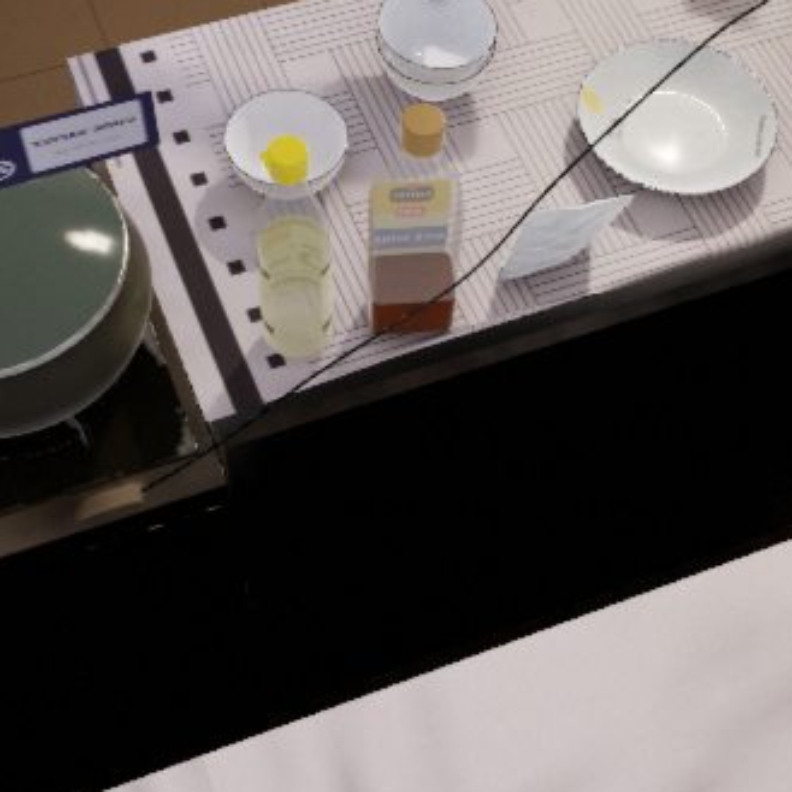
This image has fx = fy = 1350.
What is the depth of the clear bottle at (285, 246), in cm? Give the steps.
Physical span ≈ 6.1 cm
Edges: (255, 246), (332, 246)
Span in pixels = 332 − 255 = 77 px
Distance from the camera = focal length × physical span ÷ span in pixels = 1350 × 6.1 ÷ 77 = 106.9 cm
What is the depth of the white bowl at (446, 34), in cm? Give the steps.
Physical span ≈ 11.6 cm
Edges: (377, 32), (497, 32)
Span in pixels = 497 − 377 = 120 px
Distance from the camera = focal length × physical span ÷ span in pixels = 1350 × 11.6 ÷ 120 = 130.5 cm
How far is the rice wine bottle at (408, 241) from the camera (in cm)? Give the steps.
Physical span ≈ 7.7 cm
Edges: (368, 241), (461, 243)
Span in pixels = √((461 − 368)² + (243 − 241)²) = 93 px
Distance from the camera = focal length × physical span ÷ span in pixels = 1350 × 7.7 ÷ 93 = 111.8 cm
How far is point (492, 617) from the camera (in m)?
1.89
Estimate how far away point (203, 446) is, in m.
1.25
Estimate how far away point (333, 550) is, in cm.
148.8
